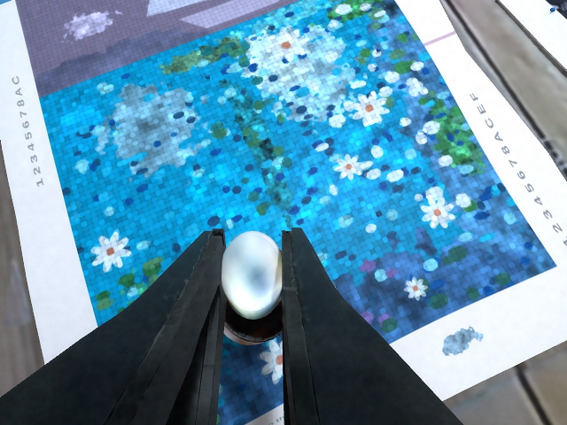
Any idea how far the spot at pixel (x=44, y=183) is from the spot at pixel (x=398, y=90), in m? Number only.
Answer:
0.187
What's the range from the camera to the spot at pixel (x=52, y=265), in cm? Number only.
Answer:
18.3
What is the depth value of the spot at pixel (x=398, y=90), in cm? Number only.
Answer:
20.8
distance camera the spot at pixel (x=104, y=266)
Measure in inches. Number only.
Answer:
7.2
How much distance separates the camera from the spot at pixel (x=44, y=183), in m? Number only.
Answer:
0.197
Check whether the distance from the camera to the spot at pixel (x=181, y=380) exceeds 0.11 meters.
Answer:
nope
